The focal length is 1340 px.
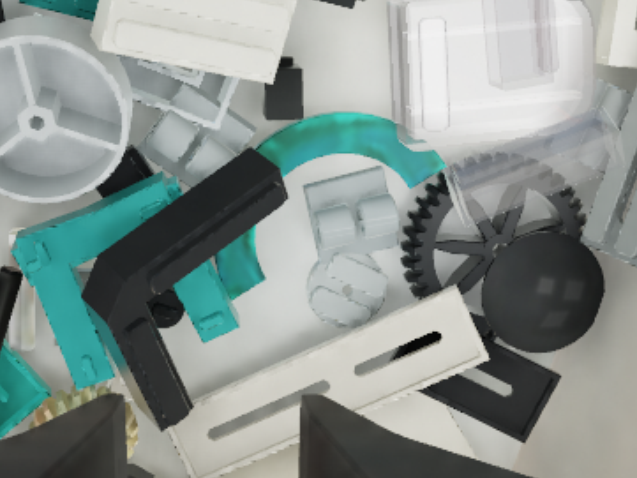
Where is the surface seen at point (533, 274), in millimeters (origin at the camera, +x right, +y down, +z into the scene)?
(42, 7, 263)

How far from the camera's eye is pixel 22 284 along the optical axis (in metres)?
0.253

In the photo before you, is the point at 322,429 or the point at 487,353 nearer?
the point at 322,429

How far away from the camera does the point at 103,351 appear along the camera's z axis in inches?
9.91

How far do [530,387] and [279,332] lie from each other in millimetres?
52

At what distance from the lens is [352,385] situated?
266 millimetres

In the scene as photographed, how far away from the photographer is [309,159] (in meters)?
0.259

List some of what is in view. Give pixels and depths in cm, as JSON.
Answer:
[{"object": "white plate", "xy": [299, 369], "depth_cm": 26.6}, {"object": "grey round wheel", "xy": [22, 71], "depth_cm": 22.7}, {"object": "clear plastic block", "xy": [510, 163], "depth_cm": 25.0}, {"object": "black dome", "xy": [526, 313], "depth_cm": 26.5}]

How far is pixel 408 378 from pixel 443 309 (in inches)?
0.60

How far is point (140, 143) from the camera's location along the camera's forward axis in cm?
25.4

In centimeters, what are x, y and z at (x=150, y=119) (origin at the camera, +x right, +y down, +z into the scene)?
(-3.2, -2.3, 25.5)

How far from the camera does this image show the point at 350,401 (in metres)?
0.267

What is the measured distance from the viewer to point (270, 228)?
265 millimetres

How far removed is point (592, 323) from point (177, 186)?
0.289 ft

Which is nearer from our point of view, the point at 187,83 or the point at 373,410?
the point at 187,83

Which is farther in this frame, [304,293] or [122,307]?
[304,293]

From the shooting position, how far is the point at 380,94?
0.262m
